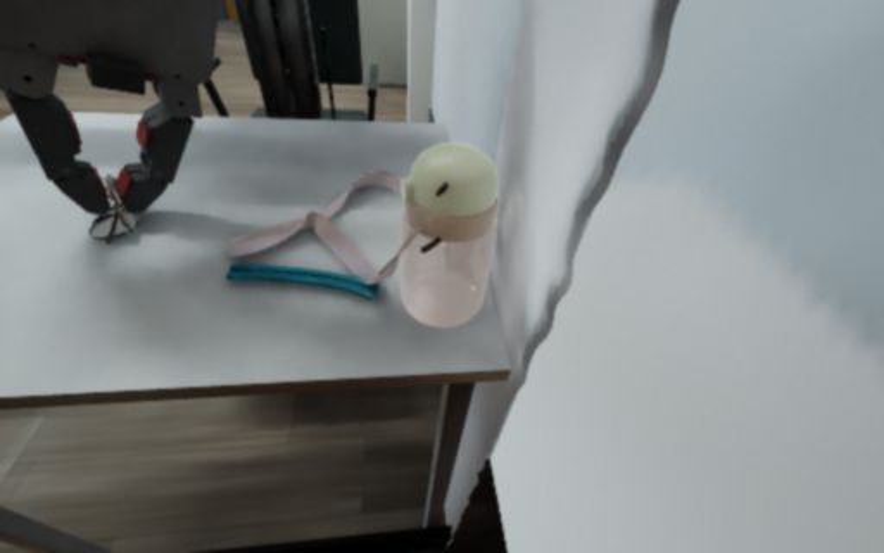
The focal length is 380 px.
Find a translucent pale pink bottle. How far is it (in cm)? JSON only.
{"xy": [446, 260], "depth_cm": 32.9}
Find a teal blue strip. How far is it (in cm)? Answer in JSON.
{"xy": [311, 279], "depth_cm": 42.6}
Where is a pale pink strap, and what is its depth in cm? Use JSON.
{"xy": [356, 265], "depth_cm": 45.5}
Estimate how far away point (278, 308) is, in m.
0.406
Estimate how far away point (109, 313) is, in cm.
38.5
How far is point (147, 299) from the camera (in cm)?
40.1
